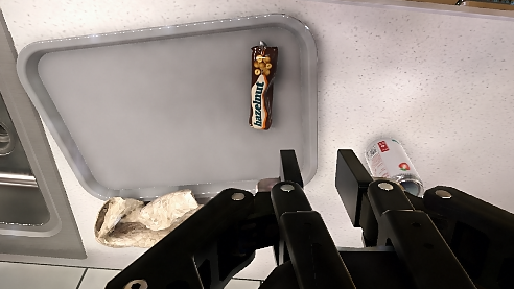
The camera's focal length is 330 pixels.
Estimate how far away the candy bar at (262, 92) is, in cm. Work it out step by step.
Physical size ≈ 12.5 cm
Opposite edges: (262, 129), (264, 41)
Size in pixels = √((264 − 262)² + (129 − 41)²) = 88 px
Depth = focal length × physical size / size in pixels = 330 × 12.5 / 88 = 46.9 cm
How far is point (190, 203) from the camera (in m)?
0.55
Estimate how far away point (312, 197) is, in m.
0.61
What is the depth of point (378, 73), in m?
0.46
